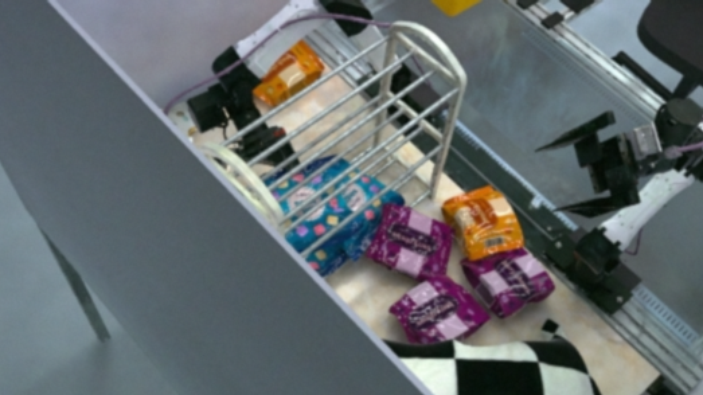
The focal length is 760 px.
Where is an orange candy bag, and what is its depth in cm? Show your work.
Pixel: (488, 226)
Edges: (455, 232), (514, 213)
Size in the image = √((514 − 455)² + (232 − 213)²) = 62 px
True size ≈ 12.9 cm
Depth = focal length × true size ÷ size in the image = 760 × 12.9 ÷ 62 = 158.1 cm
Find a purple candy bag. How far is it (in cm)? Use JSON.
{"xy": [444, 297], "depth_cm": 150.7}
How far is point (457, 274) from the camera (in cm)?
160.6
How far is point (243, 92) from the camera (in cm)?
142.5
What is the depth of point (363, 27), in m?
1.471
